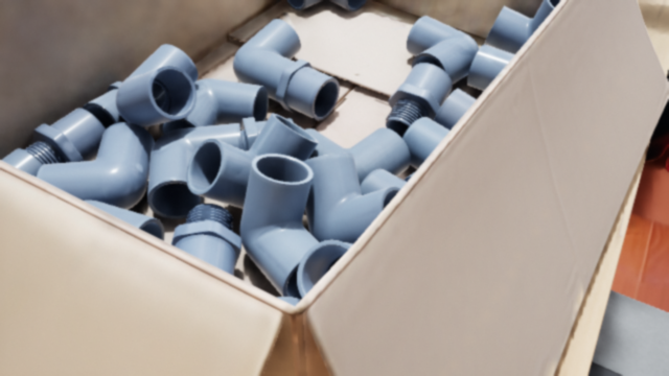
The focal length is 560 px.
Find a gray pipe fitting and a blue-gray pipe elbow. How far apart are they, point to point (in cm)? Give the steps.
Gray pipe fitting: at (302, 80), depth ≈ 31.6 cm
Blue-gray pipe elbow: at (261, 50), depth ≈ 33.8 cm
Difference in the image plane ≈ 3.4 cm
Depth difference = 33.8 − 31.6 = 2.2 cm
Distance = √(difference in the image plane² + depth difference²) = √(3.4² + 2.2²) = 4.0 cm
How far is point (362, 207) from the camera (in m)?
0.23
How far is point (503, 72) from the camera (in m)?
0.20
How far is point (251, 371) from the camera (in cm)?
12.6
